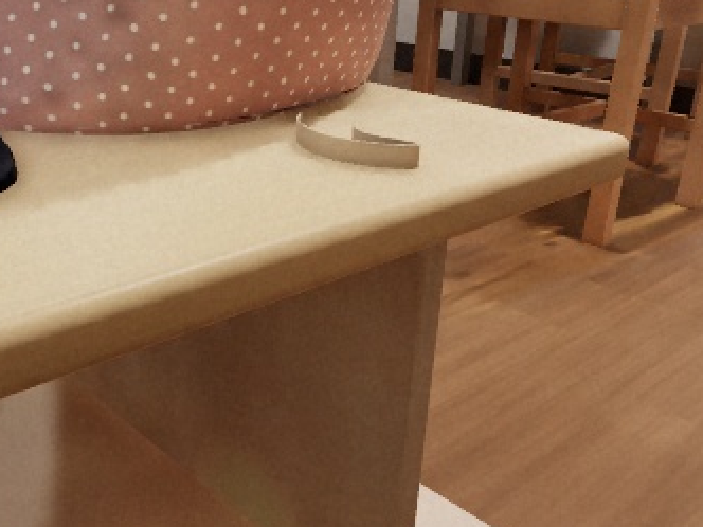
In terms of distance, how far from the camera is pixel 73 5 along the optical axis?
0.47 meters

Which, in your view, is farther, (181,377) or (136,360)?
(136,360)

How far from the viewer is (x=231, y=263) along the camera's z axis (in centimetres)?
34.0

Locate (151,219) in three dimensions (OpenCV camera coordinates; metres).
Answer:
(-0.090, -0.020, 0.373)

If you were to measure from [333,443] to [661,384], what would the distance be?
74.2cm

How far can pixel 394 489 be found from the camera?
1.762 feet

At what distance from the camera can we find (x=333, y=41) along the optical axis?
0.56 m

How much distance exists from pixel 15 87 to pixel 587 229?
51.87 inches

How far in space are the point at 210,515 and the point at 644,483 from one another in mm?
527

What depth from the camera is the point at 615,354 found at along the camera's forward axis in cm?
125.1

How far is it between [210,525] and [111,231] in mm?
372

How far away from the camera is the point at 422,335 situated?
0.50m

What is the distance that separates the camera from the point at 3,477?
0.69 m

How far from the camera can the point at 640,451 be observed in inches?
40.52

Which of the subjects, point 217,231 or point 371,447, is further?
point 371,447

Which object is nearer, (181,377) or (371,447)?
(371,447)

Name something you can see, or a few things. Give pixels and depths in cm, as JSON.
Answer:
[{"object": "beige strap", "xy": [341, 151], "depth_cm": 46.7}]

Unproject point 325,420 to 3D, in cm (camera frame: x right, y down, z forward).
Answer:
(-1.9, 10.5, 56.8)
